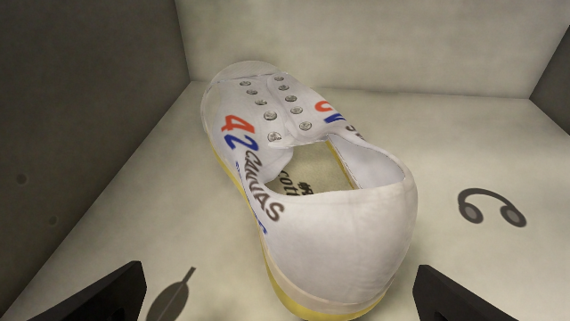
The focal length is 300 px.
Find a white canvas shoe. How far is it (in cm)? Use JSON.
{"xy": [307, 205], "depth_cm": 11.4}
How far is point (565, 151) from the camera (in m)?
0.243
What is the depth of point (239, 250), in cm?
16.9
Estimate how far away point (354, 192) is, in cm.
10.4
